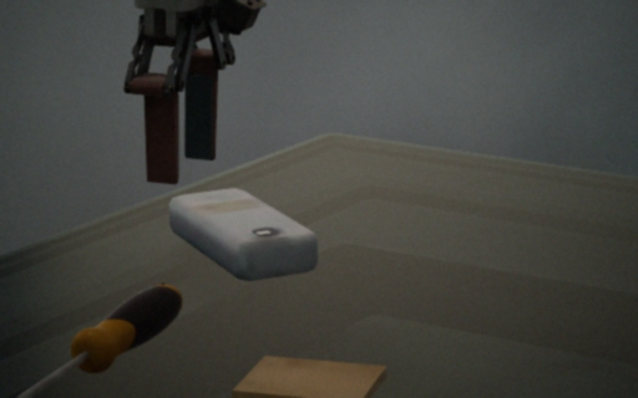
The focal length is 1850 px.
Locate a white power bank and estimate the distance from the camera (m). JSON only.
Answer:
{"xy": [278, 240], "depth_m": 1.312}

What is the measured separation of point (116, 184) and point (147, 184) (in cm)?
4.2

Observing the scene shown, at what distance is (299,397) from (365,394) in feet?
0.127

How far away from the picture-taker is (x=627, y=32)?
1.558m

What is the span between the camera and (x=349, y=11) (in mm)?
1709

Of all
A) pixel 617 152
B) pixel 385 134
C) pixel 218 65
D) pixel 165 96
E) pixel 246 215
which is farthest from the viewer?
pixel 385 134

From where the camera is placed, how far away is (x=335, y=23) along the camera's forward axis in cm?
172.1

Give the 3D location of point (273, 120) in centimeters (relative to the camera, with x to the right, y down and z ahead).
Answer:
(-4.4, -7.6, 178.8)

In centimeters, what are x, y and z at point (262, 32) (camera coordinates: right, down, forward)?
(-5.4, -15.9, 177.1)

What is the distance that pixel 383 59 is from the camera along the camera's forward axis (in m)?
1.701

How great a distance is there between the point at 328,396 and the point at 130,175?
86.4cm

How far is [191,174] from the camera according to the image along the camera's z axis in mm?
1862

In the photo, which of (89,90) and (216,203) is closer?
(216,203)

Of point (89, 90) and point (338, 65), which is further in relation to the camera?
point (89, 90)

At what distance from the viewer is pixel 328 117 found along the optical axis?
175.1cm

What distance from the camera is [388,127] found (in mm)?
1715

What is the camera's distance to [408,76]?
1.690m

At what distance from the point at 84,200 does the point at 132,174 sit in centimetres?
7.8
